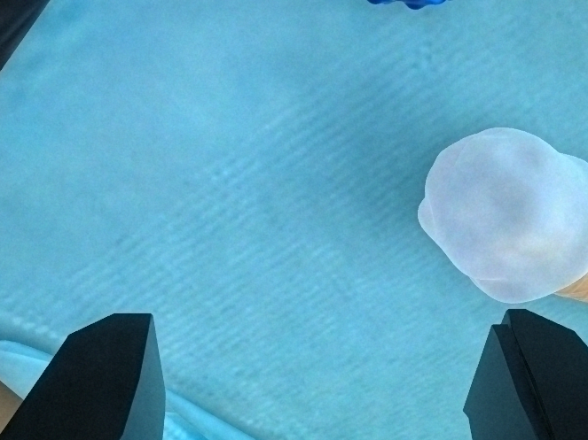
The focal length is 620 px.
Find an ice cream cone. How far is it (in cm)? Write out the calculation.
Pixel: (553, 224)
Opposite edges: (520, 302), (529, 133)
Apparent span = √((529 − 520)² + (302 − 133)²) = 169 px
Actual span ≈ 4.2 cm
Depth = focal length × actual span / apparent span = 620 × 4.2 / 169 = 15.4 cm
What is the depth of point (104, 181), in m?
0.17
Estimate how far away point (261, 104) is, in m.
0.17
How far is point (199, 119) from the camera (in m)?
0.17
